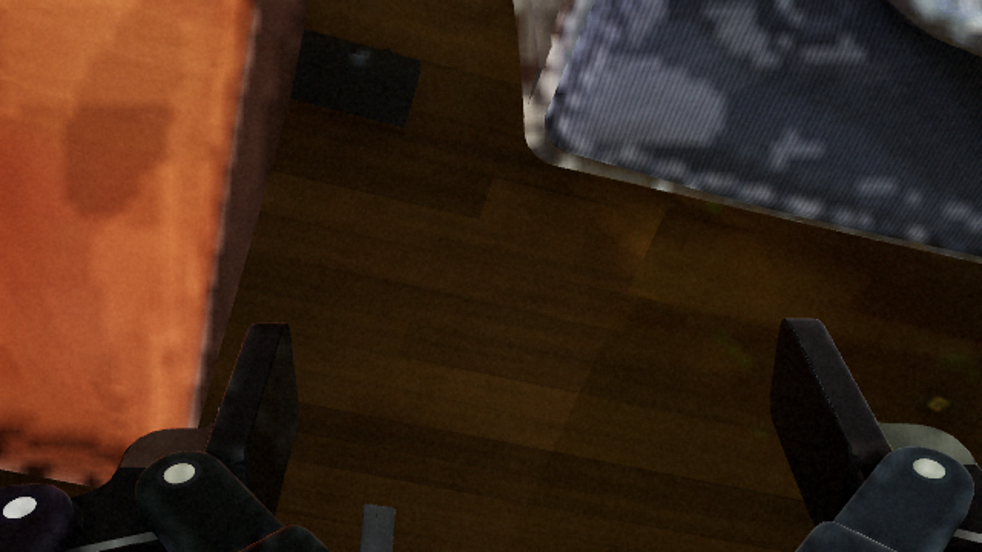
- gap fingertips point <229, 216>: 0.206 m
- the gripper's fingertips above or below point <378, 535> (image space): above
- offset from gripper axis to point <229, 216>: left 0.104 m and down 0.061 m
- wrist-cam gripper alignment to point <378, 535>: left 0.070 m and down 0.291 m
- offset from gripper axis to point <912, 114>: right 0.203 m and down 0.077 m
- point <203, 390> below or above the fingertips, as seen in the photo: below
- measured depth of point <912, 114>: 0.502 m
